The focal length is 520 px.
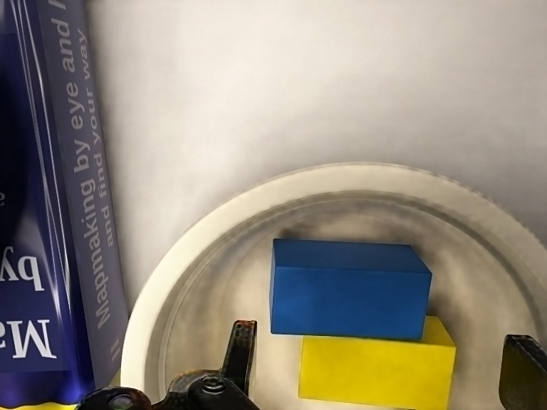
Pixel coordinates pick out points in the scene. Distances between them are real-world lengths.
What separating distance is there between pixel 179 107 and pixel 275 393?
0.134 meters

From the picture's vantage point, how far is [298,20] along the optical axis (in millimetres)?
206

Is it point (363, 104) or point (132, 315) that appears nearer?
point (132, 315)

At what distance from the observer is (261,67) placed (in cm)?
21.0

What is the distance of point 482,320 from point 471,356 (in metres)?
0.018

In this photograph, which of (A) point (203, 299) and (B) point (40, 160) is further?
(A) point (203, 299)

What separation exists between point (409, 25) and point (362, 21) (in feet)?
0.061

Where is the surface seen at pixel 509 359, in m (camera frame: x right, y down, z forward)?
(0.069, 0.045, 0.151)

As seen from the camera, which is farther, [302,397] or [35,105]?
[302,397]

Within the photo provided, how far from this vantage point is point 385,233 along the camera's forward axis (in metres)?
0.221

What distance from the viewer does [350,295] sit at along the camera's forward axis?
0.629 ft

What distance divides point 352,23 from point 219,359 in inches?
5.94

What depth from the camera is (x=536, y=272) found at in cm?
16.2

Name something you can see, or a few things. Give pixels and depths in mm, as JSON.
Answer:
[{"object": "long blue block", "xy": [310, 304], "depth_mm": 192}, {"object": "long yellow block", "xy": [422, 371], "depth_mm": 198}]

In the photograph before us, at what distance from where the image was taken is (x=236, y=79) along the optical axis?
21.2 cm

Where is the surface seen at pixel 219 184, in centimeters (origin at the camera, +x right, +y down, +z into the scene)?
(-2.3, -0.9, 22.0)

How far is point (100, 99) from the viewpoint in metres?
0.215

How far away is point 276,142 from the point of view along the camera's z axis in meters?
0.216
